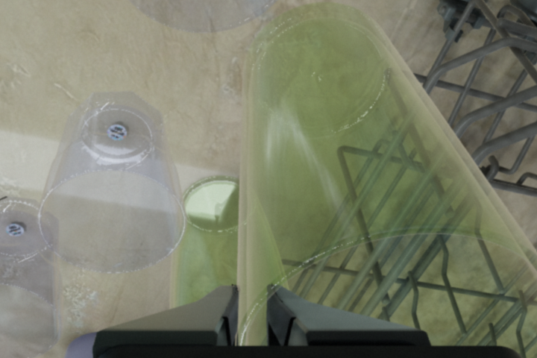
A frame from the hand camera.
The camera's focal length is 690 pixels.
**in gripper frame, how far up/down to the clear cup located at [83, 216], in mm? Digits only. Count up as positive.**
-67

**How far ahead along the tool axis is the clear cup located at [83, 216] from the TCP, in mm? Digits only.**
226

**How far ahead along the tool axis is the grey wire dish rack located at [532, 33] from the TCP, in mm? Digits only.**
177

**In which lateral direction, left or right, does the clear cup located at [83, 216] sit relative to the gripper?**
left

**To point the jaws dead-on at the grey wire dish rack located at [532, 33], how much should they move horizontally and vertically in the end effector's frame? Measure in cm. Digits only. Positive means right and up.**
+14.1, +5.1

